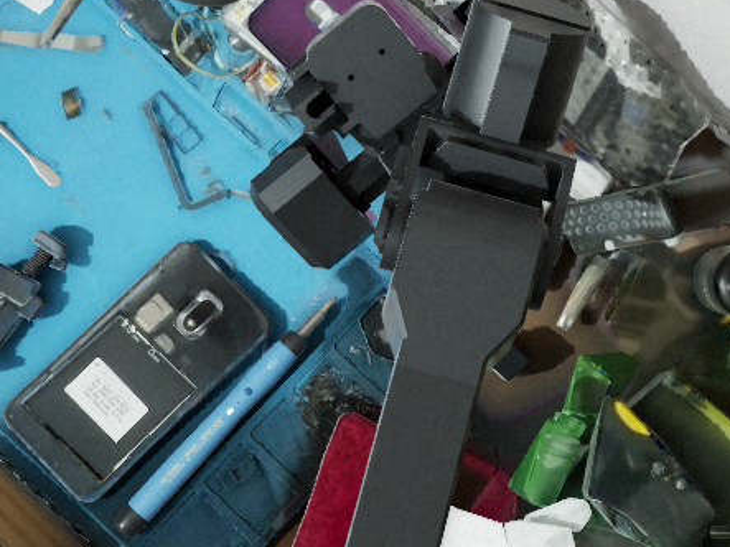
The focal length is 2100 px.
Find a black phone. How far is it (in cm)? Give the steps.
Location: (191, 340)
Edges: (41, 462), (232, 280)
Size in pixels = √((232 − 41)² + (462 − 280)²) = 264 px
True size ≈ 14.5 cm
Distance from the camera = focal length × true size ÷ size in pixels = 2100 × 14.5 ÷ 264 = 115.3 cm
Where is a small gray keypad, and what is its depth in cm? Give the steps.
Location: (620, 218)
Edges: (615, 192), (626, 247)
Size in pixels = √((626 − 615)² + (247 − 192)²) = 56 px
True size ≈ 3.1 cm
Distance from the camera = focal length × true size ÷ size in pixels = 2100 × 3.1 ÷ 56 = 116.2 cm
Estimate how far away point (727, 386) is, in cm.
119.3
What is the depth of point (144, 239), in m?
1.186
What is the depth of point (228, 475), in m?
1.180
